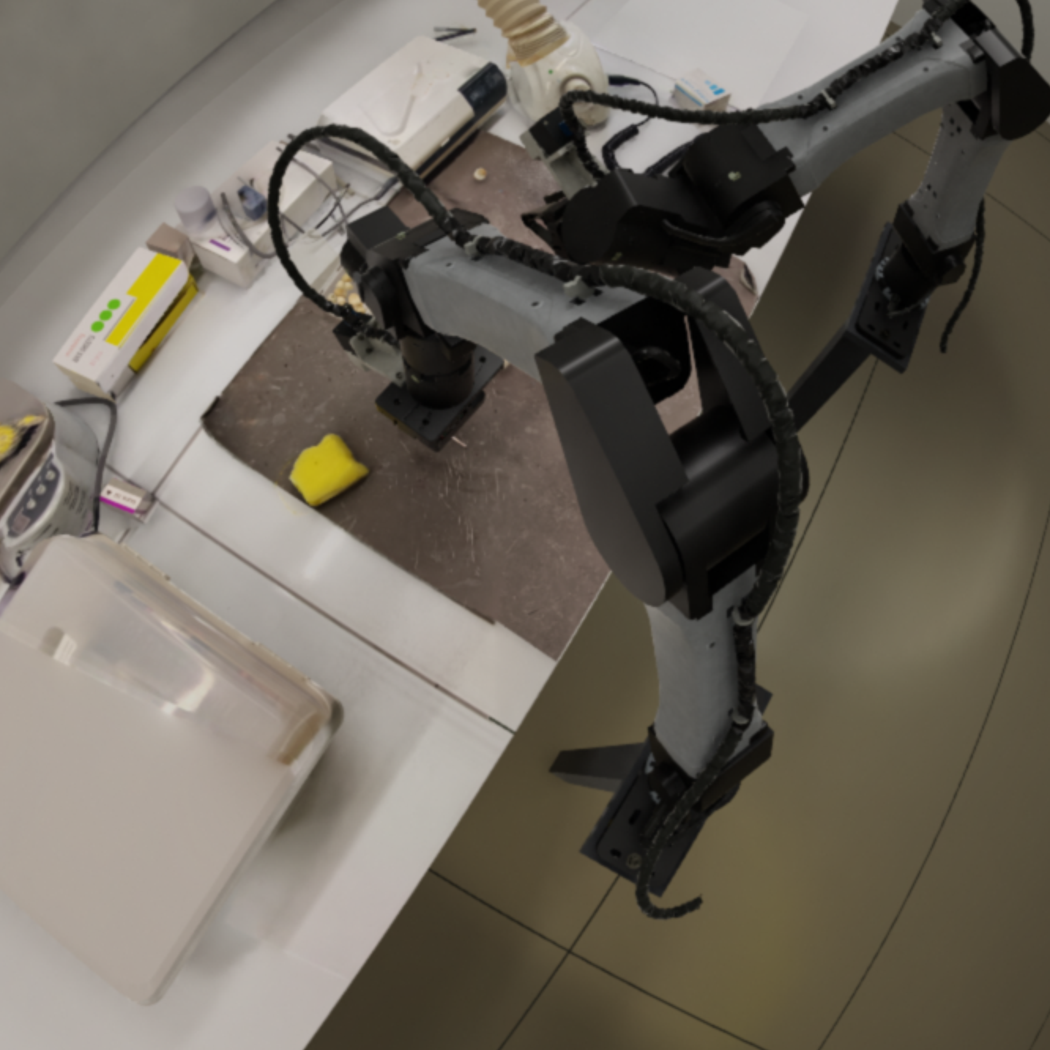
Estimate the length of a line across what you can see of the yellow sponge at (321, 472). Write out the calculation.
Actual size: about 6.1 cm
Edges: (299, 488), (351, 452)
Size in the image = sqrt((351 - 299)^2 + (488 - 452)^2) = 63 px
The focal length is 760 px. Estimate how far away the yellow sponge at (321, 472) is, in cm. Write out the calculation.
Distance = focal length * actual size / size in the image = 760 * 6.1 / 63 = 73.6 cm
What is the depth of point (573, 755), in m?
1.18
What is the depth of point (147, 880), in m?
0.50
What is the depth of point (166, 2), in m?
0.77
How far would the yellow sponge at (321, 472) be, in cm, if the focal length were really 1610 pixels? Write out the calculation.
Distance = focal length * actual size / size in the image = 1610 * 6.1 / 63 = 155.9 cm
